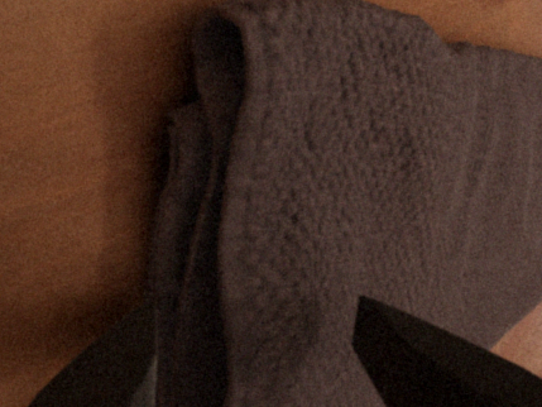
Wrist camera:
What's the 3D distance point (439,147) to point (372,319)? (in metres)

0.082 m.

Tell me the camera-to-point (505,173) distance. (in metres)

0.305 m.

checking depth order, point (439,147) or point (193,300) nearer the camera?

Point (193,300).

